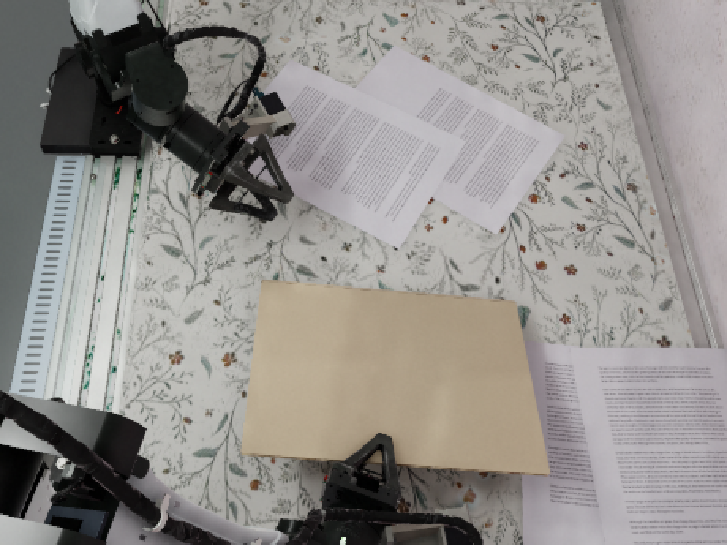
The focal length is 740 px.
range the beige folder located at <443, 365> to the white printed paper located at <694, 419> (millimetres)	320
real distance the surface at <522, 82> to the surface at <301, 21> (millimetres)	358
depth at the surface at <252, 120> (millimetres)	863
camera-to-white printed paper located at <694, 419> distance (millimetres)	889
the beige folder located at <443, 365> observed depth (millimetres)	822
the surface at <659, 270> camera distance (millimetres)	989
